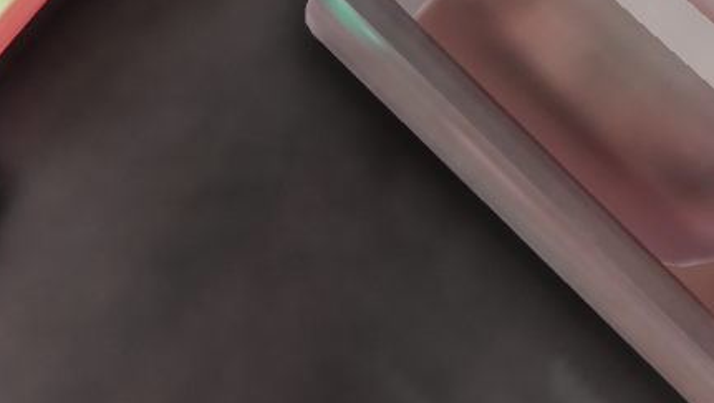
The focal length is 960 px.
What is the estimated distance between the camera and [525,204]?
133mm

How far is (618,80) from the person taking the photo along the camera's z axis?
0.369 feet

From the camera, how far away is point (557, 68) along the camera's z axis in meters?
0.12

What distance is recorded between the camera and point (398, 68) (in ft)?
0.41

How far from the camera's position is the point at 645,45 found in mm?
109

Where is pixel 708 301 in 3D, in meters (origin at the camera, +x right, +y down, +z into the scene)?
(0.046, 0.013, 0.137)

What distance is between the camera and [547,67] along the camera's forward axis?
0.382 feet

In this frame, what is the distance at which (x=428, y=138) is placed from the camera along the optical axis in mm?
150

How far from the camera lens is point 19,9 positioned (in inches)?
5.29

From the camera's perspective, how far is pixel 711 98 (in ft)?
0.36

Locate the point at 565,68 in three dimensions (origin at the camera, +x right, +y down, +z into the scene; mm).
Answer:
(23, -15, 115)

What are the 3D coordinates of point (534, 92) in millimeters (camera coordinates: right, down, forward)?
(21, -13, 122)
